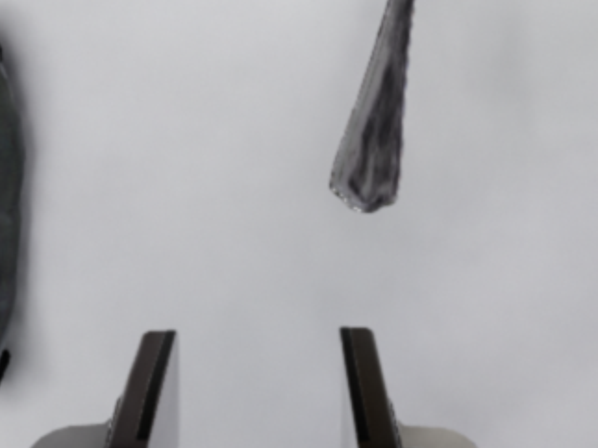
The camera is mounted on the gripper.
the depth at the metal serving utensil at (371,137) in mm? 240mm.
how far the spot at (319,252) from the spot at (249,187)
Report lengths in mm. 44mm.
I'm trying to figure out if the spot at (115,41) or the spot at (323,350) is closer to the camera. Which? The spot at (115,41).
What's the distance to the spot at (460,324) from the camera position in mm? 381mm.
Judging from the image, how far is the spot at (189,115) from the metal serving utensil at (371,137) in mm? 125mm.
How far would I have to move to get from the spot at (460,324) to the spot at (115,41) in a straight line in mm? 197mm.
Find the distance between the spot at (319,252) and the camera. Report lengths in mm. 368mm.
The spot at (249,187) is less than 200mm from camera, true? No.
